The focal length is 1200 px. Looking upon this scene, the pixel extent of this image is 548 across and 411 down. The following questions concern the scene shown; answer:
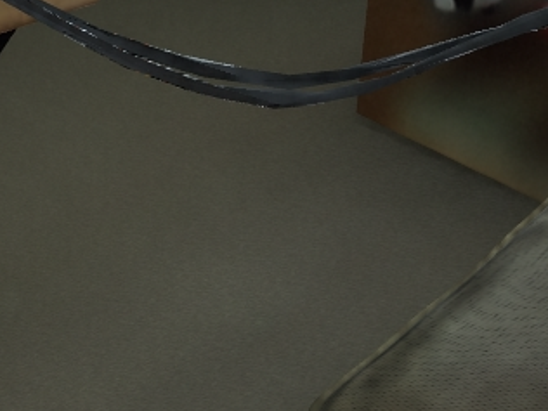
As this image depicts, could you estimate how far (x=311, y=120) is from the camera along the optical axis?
92.35 inches

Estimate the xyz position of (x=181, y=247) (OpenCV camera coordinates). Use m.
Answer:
(-0.149, 0.066, 1.902)

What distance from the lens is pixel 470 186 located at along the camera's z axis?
1999 mm

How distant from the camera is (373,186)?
2038 millimetres

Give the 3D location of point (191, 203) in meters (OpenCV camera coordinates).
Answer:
(-0.142, -0.003, 2.048)

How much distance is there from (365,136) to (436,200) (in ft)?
1.045

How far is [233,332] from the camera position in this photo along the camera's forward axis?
164.9cm

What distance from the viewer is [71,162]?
7.477 feet

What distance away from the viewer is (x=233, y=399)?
1500mm

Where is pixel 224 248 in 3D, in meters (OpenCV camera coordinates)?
(-0.079, 0.068, 1.881)

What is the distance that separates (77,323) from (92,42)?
1.396m

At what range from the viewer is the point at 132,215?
2.028m

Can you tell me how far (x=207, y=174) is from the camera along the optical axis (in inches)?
84.95

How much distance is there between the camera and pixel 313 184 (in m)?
2.069
